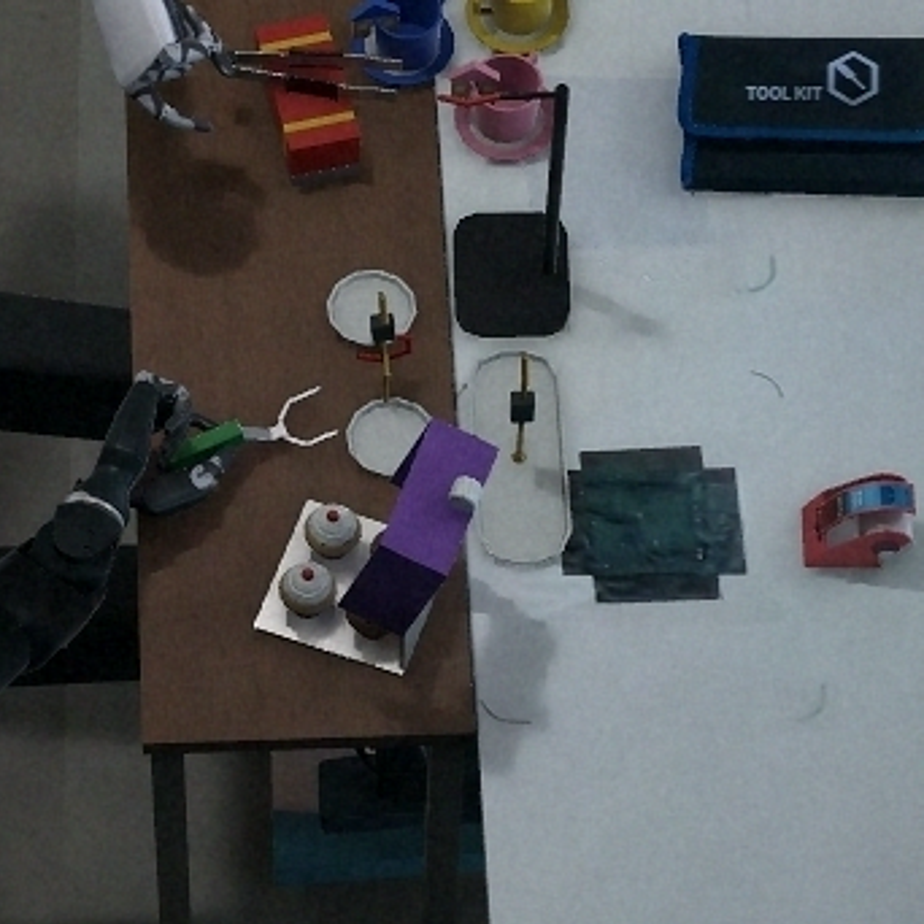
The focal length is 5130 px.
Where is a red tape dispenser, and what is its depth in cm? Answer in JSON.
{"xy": [892, 495], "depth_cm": 425.8}
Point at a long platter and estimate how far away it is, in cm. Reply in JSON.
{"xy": [506, 528], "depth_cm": 433.8}
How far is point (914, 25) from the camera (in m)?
4.59
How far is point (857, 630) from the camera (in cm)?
427.8
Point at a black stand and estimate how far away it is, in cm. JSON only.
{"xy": [506, 298], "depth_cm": 444.6}
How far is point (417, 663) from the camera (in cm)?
427.8
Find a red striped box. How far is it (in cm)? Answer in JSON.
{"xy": [333, 128], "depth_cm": 448.6}
